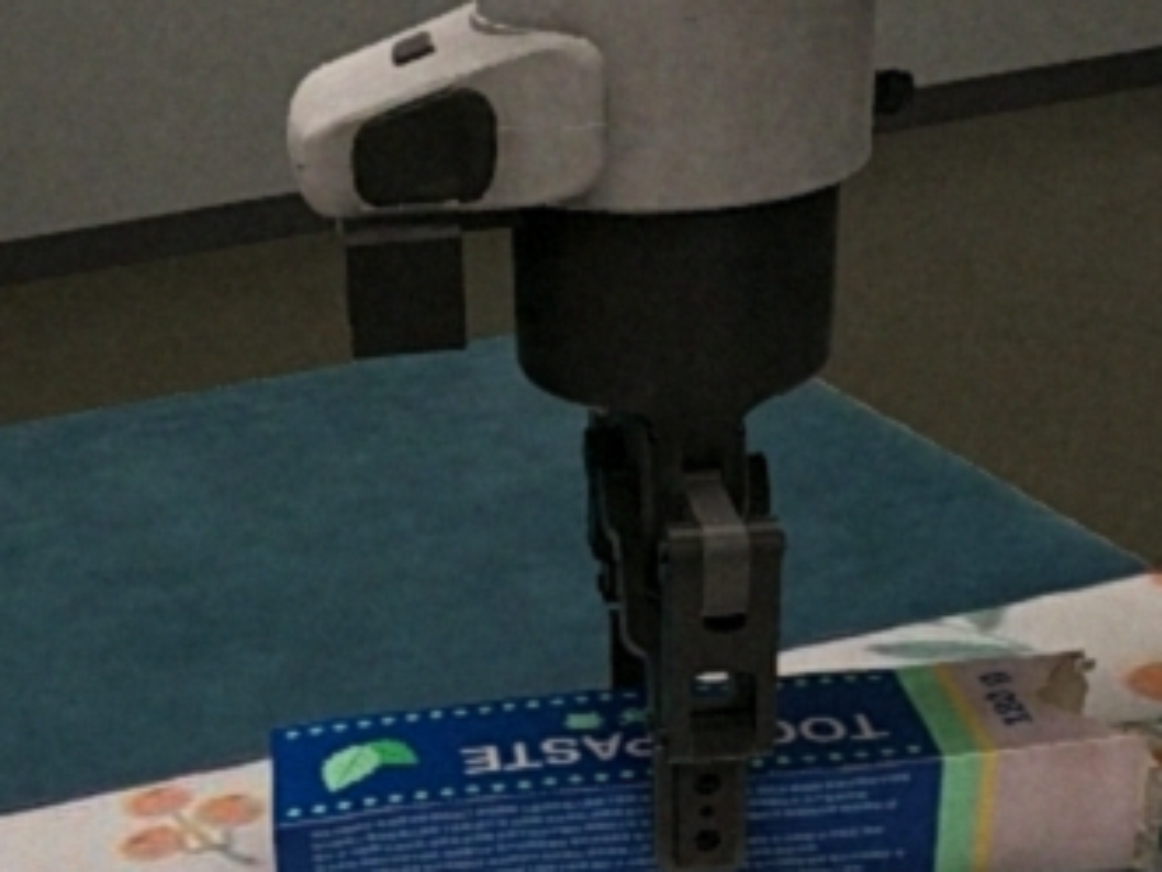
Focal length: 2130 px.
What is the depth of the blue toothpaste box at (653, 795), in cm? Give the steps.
Actual size ≈ 21.9 cm
Edge pixels: (273, 825), (1151, 757)
Size in the image = √((1151 − 273)² + (825 − 757)²) = 881 px
Distance = focal length × actual size ÷ size in the image = 2130 × 21.9 ÷ 881 = 52.9 cm
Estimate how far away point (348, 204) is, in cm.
46.4
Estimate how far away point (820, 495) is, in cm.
79.3
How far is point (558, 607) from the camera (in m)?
0.73
